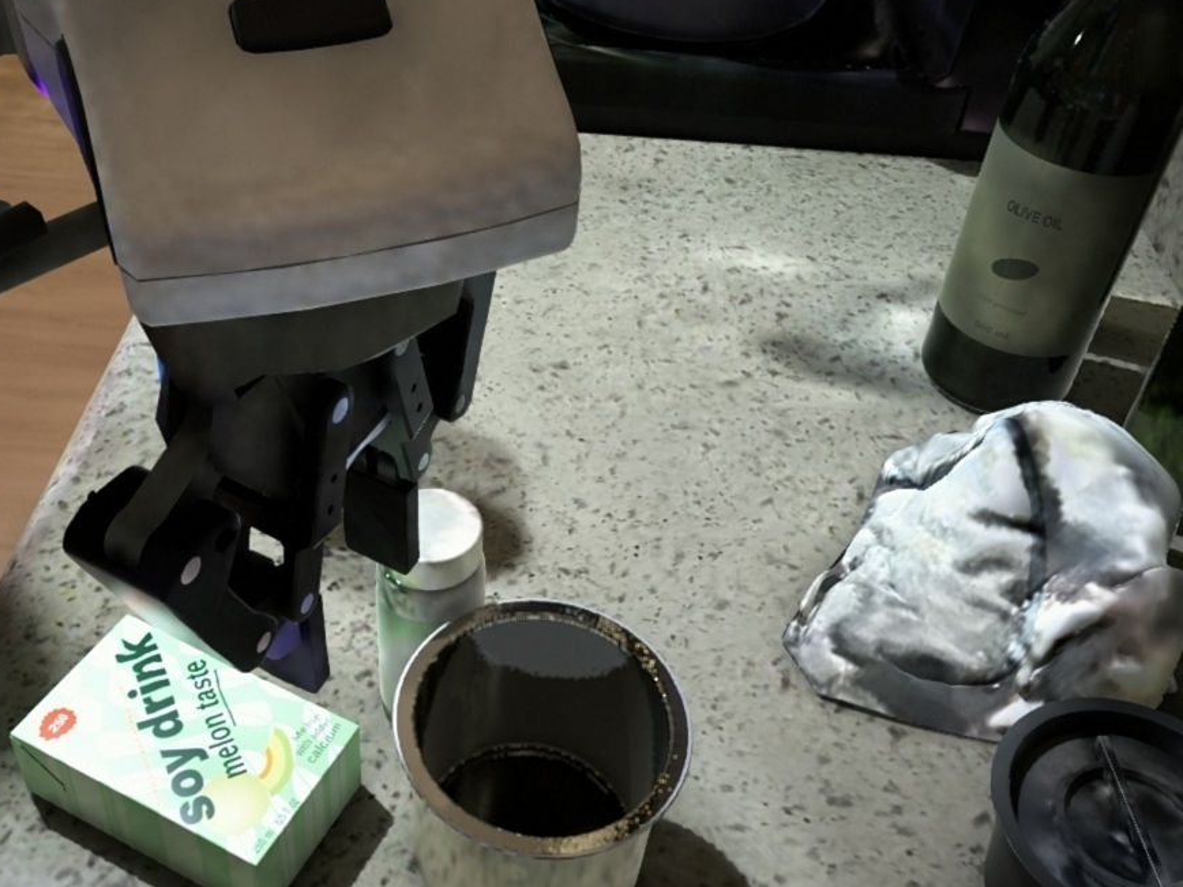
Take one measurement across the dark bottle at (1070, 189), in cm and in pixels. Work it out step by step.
Real size ≈ 7.8 cm
Endpoints: (984, 159), (1146, 216)
Apparent size = √((1146 - 984)² + (216 - 159)²) = 172 px
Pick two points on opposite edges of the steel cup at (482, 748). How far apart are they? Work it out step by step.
Real size ≈ 9.3 cm
Endpoints: (392, 705), (650, 828)
Apparent size = √((650 - 392)² + (828 - 705)²) = 286 px
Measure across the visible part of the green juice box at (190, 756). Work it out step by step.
Real size ≈ 11.5 cm
Endpoints: (58, 684), (327, 831)
Apparent size = √((327 - 58)² + (831 - 684)²) = 307 px
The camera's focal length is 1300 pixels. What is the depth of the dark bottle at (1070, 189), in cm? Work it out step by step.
Distance = focal length · real size / apparent size = 1300 · 7.8 / 172 = 59.0 cm
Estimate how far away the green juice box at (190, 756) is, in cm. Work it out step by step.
Distance = focal length · real size / apparent size = 1300 · 11.5 / 307 = 48.7 cm
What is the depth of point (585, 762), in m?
0.51
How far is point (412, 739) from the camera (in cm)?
42.7
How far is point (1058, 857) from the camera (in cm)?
44.2
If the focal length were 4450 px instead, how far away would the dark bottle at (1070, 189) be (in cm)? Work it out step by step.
Distance = focal length · real size / apparent size = 4450 · 7.8 / 172 = 201.8 cm
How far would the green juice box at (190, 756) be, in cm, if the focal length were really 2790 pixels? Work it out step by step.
Distance = focal length · real size / apparent size = 2790 · 11.5 / 307 = 104.5 cm
